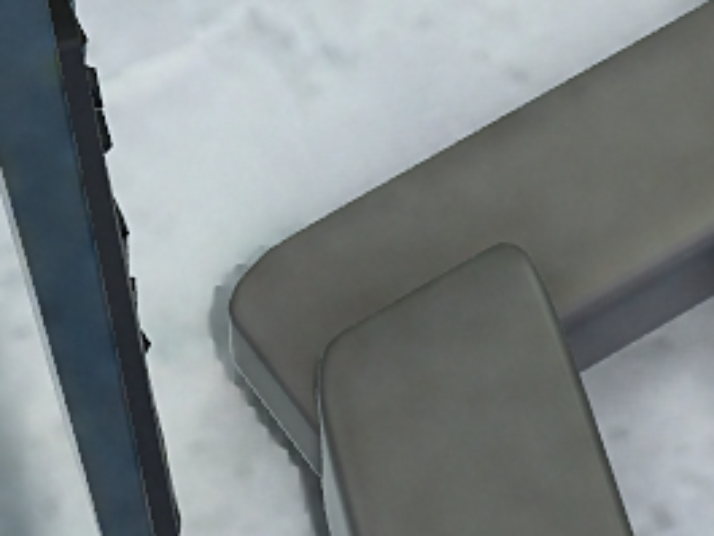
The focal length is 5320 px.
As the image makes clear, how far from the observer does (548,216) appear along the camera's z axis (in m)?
0.542

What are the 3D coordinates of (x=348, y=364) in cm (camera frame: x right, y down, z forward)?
(-0.1, 1.0, 52.8)

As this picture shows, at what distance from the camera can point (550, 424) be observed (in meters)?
0.523

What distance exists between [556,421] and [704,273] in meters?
0.031

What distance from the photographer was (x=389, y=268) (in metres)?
0.539

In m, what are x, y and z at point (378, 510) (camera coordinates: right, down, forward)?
(0.002, 0.024, 0.519)

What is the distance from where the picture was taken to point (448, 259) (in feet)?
1.769

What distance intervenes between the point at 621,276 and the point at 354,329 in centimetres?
2.9

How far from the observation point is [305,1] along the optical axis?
580 millimetres

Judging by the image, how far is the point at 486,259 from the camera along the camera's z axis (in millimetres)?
534

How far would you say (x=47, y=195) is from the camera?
426mm

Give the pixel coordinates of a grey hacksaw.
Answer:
(365, 348)

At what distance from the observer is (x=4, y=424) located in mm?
554

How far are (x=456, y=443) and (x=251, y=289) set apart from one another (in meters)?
0.030

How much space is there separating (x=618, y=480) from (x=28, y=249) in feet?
0.436
